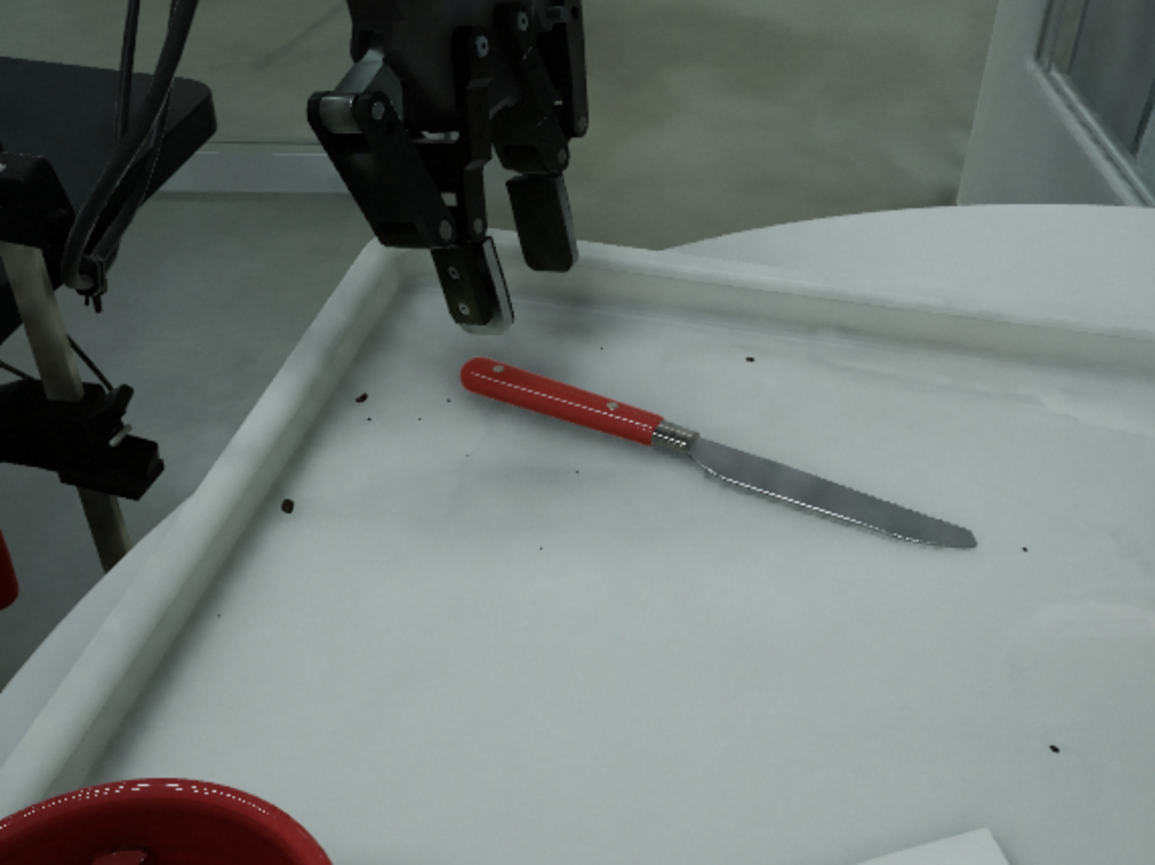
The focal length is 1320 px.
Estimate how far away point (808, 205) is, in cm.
223.4
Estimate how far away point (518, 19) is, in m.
0.443
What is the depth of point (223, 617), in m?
0.427
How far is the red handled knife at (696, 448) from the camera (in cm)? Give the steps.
Actual size: about 20.9 cm
Endpoints: (461, 367), (976, 546)
Size in pixels = sqrt((976 - 461)^2 + (546 - 367)^2) = 545 px
Depth = focal length * actual size / size in pixels = 1320 * 20.9 / 545 = 50.6 cm
